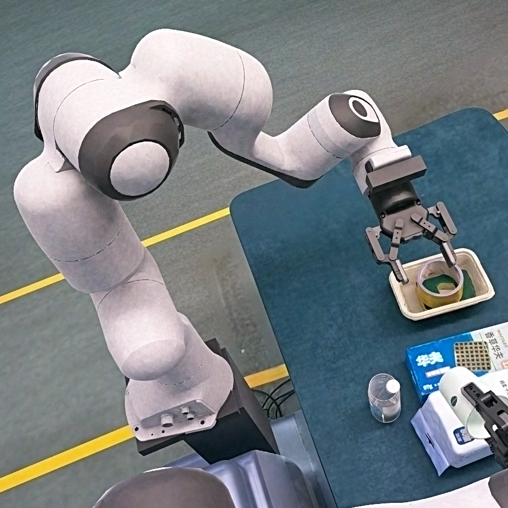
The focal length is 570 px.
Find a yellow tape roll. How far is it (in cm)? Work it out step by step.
Pixel: (444, 300)
Edge pixels: (417, 283), (463, 283)
Span in pixels = 463 - 417 = 46 px
Actual span ≈ 8.7 cm
Depth = focal length · actual span / span in pixels = 570 · 8.7 / 46 = 107.8 cm
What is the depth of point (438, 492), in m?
0.973
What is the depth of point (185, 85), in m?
0.636
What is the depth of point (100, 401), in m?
2.010
